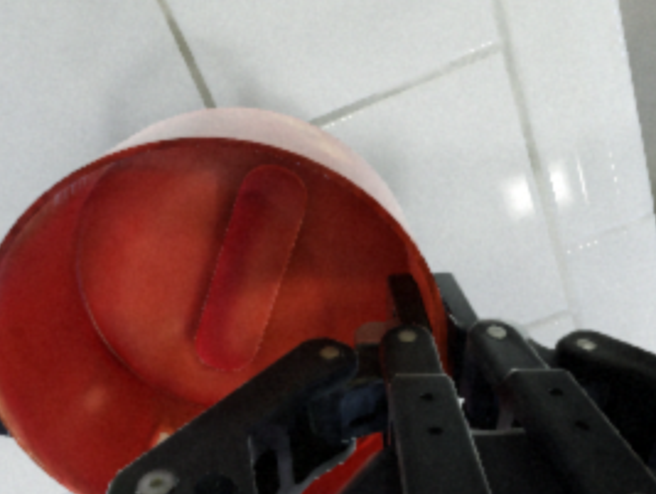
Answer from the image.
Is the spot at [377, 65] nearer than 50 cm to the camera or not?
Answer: yes
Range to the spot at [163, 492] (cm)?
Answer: 8.2 cm or so.
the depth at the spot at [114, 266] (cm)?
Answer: Somewhere near 19.3 cm.
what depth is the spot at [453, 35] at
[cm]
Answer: I'd estimate 20.0 cm.
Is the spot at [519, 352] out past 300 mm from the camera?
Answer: no
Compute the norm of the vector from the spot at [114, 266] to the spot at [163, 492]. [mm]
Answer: Roughly 125 mm in a straight line.
